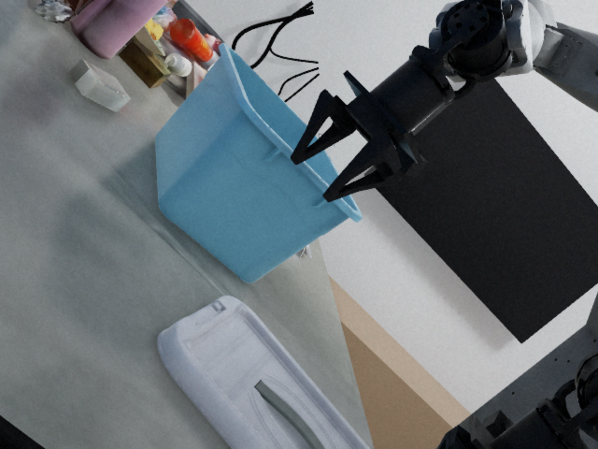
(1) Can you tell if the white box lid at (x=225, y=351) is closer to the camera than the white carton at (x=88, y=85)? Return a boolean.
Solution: True
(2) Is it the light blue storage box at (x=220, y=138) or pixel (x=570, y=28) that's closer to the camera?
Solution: Closer: the light blue storage box at (x=220, y=138)
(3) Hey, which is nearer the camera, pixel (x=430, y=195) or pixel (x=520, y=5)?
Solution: pixel (x=520, y=5)
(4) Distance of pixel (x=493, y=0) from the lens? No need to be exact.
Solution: It's 74 centimeters away.
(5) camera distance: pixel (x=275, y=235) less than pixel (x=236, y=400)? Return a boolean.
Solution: False
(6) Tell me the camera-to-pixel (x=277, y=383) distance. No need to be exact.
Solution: Close to 78 centimeters.
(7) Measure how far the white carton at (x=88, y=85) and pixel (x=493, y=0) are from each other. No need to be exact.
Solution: The distance is about 52 centimeters.
